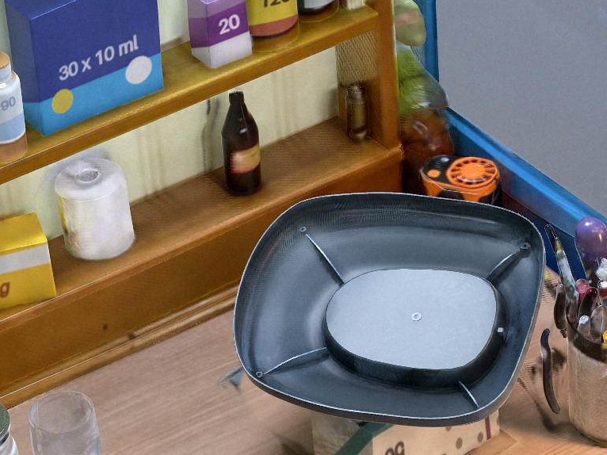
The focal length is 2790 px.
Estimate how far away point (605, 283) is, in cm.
270.7
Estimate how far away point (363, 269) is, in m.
2.80
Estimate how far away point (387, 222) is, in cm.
280.9
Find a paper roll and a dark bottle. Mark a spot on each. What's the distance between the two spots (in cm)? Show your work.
Paper roll: pixel (87, 228), depth ≈ 295.0 cm
Dark bottle: pixel (245, 136), depth ≈ 301.3 cm
Offset in the image plane ≈ 19.5 cm
Depth offset = 301.3 - 295.0 = 6.3 cm
Total distance = √(offset in the image plane² + depth offset²) = √(19.5² + 6.3²) = 20.5 cm
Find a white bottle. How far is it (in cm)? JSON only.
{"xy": [3, 137], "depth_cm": 280.3}
